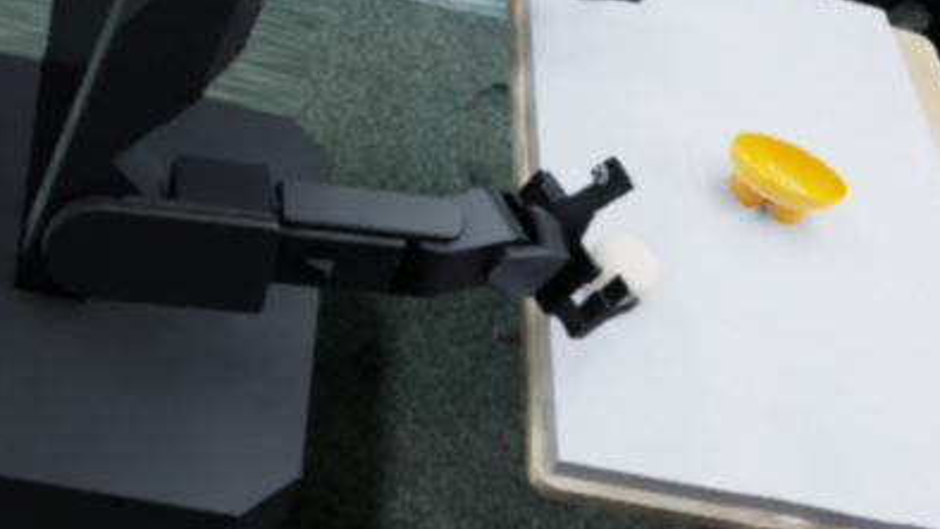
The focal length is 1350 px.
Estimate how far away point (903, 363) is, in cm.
132.1
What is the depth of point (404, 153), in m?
2.18
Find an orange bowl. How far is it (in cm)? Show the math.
Pixel: (757, 182)
Endpoints: (730, 156), (834, 205)
Apparent size = √((834 − 730)² + (205 − 156)²) = 115 px
True size ≈ 11.7 cm
Distance = focal length × true size ÷ apparent size = 1350 × 11.7 ÷ 115 = 137.3 cm
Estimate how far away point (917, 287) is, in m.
1.41
